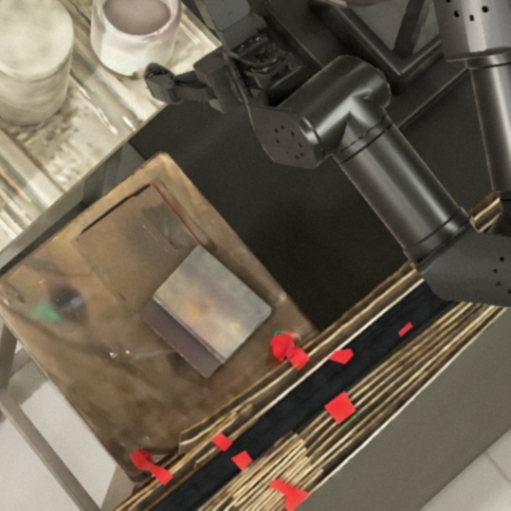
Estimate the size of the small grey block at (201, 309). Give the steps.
Real span ≈ 11.7 cm
Endpoints: (167, 278), (240, 344)
Span in the image = √((240 - 167)² + (344 - 278)²) = 98 px
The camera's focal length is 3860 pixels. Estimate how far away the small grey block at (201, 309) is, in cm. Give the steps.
Depth = focal length · real span / span in the image = 3860 · 11.7 / 98 = 460.8 cm
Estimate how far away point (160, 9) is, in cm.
459.5
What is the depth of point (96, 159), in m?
4.616
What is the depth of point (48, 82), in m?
4.479
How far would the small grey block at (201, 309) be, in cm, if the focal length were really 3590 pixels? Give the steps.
Depth = focal length · real span / span in the image = 3590 · 11.7 / 98 = 428.6 cm
